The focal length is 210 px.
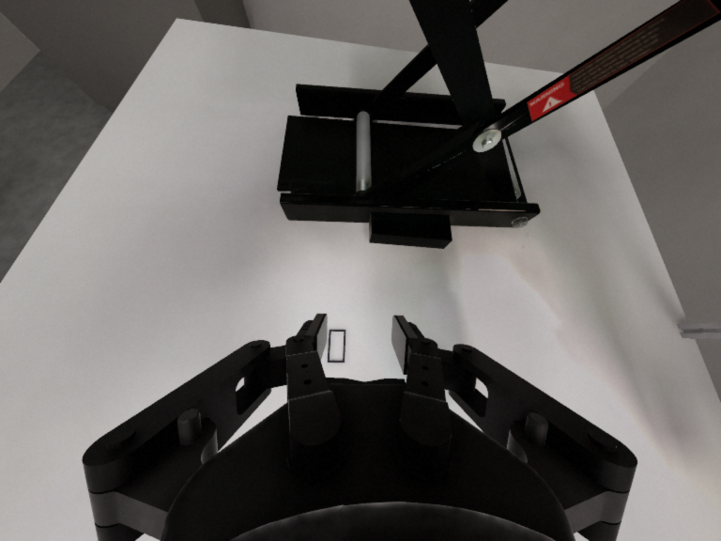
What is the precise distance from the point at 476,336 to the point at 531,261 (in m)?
0.16

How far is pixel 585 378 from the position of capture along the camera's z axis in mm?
275

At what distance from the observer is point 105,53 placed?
1.01 m

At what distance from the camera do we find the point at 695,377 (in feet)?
0.94

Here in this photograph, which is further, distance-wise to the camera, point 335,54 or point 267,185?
point 335,54

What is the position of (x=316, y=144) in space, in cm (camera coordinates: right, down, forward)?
(-7.5, -21.8, 36.3)

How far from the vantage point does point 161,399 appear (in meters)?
0.07

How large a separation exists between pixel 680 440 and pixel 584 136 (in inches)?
20.10

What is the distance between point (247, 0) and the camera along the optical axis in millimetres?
1131

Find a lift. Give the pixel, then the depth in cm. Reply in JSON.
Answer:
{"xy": [341, 154], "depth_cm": 35.9}

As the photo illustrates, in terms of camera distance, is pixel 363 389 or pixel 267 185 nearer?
pixel 363 389

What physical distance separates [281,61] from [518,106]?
1.595 feet

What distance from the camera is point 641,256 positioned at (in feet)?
1.12

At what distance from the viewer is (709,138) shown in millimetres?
1000

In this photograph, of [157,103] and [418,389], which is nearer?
[418,389]

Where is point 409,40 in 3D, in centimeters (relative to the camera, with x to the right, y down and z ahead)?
(28.7, -133.8, 122.5)

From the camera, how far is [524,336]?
28.7 centimetres

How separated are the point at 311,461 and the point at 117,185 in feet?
1.58
